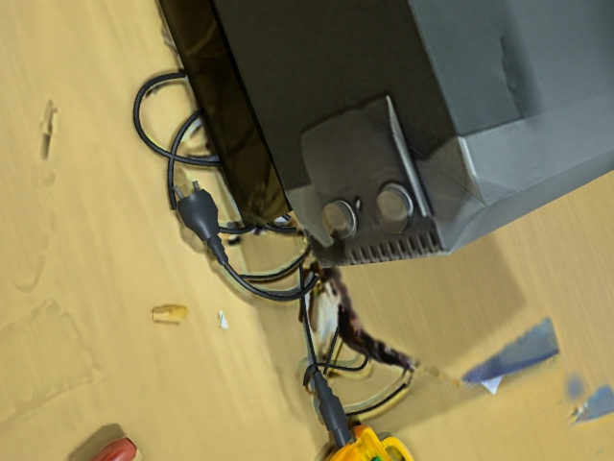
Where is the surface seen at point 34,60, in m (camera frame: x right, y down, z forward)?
(-0.179, -0.111, 0.448)

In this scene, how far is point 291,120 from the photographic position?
41.2 cm

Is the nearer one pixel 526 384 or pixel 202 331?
pixel 202 331

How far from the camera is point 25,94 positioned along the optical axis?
441 mm

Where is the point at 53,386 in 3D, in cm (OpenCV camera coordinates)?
(-15.6, 9.6, 41.9)

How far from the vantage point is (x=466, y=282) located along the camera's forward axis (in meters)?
0.635

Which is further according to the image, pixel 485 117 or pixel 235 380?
pixel 235 380

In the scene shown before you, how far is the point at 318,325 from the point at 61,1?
0.297 m

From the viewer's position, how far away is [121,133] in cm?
47.2

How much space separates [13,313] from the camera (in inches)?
16.30

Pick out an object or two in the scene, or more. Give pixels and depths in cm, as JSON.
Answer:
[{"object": "black power cord", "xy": [182, 129], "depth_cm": 49.4}, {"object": "yellow scrap", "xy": [177, 317], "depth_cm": 46.9}]

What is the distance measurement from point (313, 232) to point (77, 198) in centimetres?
15.8

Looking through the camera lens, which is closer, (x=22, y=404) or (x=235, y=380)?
(x=22, y=404)

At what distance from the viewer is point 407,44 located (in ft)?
1.115

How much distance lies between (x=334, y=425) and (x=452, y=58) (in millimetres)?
291

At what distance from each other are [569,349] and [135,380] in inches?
18.04

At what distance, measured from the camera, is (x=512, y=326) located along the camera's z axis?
2.164ft

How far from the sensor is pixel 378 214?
377 mm
